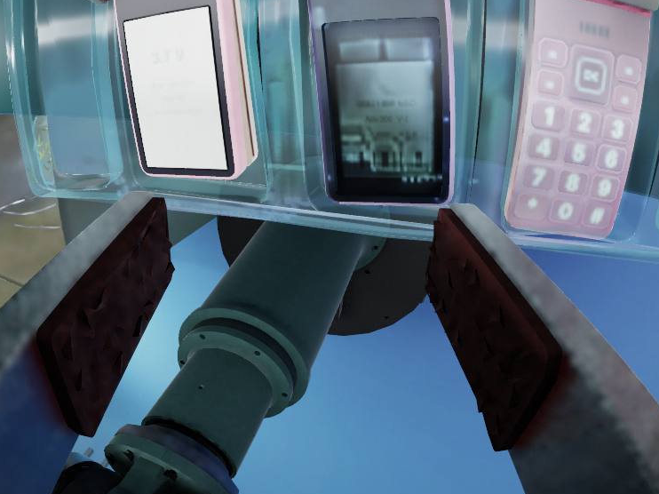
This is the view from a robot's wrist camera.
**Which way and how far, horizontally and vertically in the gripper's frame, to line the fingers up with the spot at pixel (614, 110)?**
Right by 0.124 m, then up by 0.024 m.

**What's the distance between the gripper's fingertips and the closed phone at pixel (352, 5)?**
About 0.103 m.

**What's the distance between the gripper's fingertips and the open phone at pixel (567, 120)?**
About 0.127 m.

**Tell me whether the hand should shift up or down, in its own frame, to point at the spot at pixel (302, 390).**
Down.

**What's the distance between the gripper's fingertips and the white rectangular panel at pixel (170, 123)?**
About 0.116 m.

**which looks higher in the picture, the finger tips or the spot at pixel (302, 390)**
The finger tips.

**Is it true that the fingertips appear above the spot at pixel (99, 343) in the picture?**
Yes.

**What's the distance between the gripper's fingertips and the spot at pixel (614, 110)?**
About 0.142 m.

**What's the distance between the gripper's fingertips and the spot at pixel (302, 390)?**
About 0.399 m.

